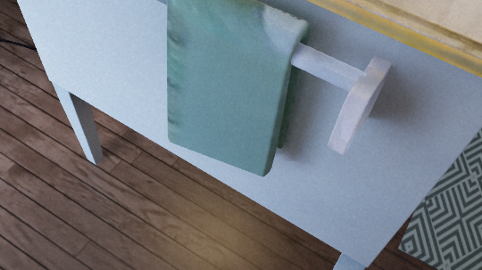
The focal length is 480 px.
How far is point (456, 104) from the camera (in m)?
0.489
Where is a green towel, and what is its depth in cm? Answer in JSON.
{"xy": [222, 86], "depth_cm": 57.5}
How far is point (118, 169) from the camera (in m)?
1.305
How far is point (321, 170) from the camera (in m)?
0.705
